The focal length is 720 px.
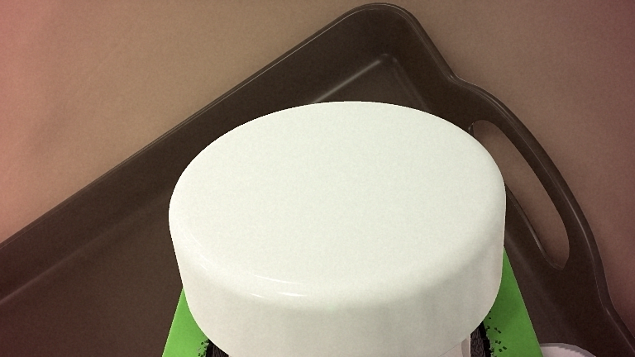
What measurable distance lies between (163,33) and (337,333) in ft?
1.46

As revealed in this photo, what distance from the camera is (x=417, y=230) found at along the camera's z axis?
10.4 centimetres

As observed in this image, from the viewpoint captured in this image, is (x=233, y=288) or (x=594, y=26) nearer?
(x=233, y=288)

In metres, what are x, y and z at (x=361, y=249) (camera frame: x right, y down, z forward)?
(0.006, 0.010, 0.102)

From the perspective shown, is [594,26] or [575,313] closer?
[575,313]

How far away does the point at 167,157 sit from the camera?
0.44 meters

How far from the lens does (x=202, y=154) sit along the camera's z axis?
0.13 meters

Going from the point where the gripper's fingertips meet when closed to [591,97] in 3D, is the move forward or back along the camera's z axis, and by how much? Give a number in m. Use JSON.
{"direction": "forward", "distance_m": 0.218}

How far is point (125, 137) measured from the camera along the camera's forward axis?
49.2 centimetres

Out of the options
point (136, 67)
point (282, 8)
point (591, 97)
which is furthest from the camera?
point (136, 67)

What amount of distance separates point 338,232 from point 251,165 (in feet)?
0.08

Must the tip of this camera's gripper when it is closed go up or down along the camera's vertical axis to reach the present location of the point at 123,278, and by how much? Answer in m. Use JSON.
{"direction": "down", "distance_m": 0.038}

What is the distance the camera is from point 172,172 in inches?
17.66

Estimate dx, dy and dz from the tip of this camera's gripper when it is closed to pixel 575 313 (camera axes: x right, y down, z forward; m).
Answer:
(0.111, 0.038, 0.172)

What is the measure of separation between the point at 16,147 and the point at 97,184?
0.12 m

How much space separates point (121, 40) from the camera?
52.5 cm

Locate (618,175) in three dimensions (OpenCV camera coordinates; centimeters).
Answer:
(14.9, -0.1, 35.7)

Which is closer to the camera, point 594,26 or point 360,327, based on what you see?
point 360,327

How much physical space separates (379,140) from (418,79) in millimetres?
289

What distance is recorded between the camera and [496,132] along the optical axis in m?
0.39

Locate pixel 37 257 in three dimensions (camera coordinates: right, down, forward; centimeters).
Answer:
(-18.1, 5.1, 46.6)

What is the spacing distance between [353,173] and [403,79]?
12.16 inches

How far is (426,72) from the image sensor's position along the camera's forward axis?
39.5cm

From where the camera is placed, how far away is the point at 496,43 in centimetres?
40.7

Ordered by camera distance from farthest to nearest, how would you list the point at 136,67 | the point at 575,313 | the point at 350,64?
the point at 136,67 → the point at 350,64 → the point at 575,313

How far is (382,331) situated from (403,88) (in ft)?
1.08

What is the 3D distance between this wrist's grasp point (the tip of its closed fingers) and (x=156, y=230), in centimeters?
31.2
